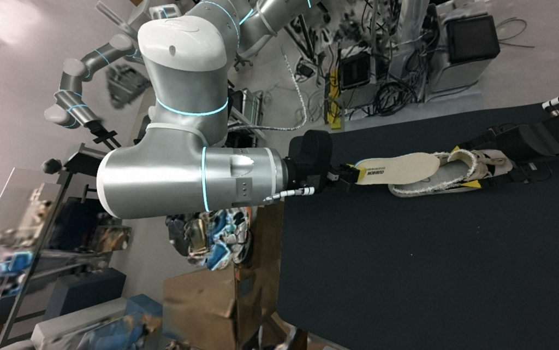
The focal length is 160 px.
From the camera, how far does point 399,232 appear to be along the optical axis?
0.496 metres

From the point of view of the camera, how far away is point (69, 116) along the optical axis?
1069 mm

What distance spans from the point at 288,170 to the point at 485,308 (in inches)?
23.26

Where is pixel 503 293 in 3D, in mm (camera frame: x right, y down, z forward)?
(527, 280, 382)

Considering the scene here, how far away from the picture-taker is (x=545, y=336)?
34.5 centimetres

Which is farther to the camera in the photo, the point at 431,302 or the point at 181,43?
the point at 431,302

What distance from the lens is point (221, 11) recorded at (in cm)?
30.3

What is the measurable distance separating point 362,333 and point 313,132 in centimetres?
60.3

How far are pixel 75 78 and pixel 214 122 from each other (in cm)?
168.3

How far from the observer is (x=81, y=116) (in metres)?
1.058

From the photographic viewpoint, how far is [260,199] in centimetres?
25.2

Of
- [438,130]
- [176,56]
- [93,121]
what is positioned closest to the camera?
[176,56]

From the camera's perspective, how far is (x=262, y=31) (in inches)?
18.39

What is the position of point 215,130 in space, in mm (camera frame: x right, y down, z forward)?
(-106, -74, 268)

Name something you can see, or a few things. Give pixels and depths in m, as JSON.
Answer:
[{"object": "cream insole", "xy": [415, 171], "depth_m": 0.406}]

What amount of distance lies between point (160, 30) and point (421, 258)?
719 millimetres

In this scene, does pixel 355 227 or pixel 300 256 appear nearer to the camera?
pixel 355 227

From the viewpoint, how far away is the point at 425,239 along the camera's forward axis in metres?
0.466
